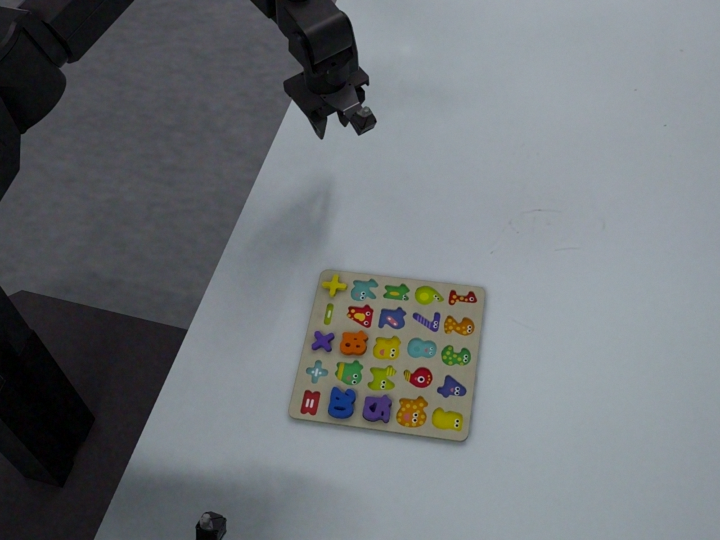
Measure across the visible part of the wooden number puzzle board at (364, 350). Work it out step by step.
Physical size ≈ 22.8 cm
Endpoints: (303, 343), (476, 365)
Size in pixels = √((476 − 303)² + (365 − 343)²) = 174 px
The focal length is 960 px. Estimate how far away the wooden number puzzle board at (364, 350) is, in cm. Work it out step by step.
Depth = focal length × physical size / size in pixels = 960 × 22.8 / 174 = 125.8 cm
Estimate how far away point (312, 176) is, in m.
1.422
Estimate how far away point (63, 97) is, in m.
2.647
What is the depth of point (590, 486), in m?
1.141
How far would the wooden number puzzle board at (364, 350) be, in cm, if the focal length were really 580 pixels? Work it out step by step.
Depth = focal length × physical size / size in pixels = 580 × 22.8 / 174 = 76.0 cm
